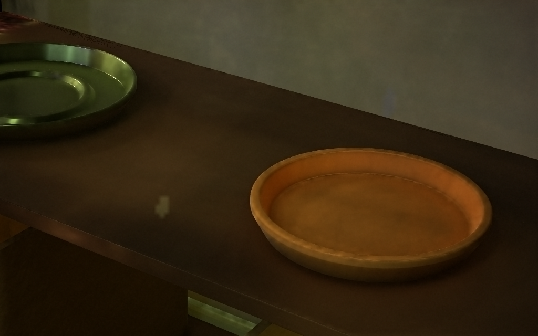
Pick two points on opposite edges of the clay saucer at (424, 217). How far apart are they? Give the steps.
True size: about 17.4 cm
Edge pixels: (250, 203), (490, 227)
Apparent size = sqrt((490 - 250)^2 + (227 - 203)^2) = 241 px
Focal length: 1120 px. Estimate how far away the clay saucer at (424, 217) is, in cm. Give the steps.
Distance = focal length * true size / apparent size = 1120 * 17.4 / 241 = 80.9 cm
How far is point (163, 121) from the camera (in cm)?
100.8
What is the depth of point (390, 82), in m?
1.022
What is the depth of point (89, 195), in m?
0.876
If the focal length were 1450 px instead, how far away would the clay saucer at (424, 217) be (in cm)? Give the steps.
Distance = focal length * true size / apparent size = 1450 * 17.4 / 241 = 104.7 cm
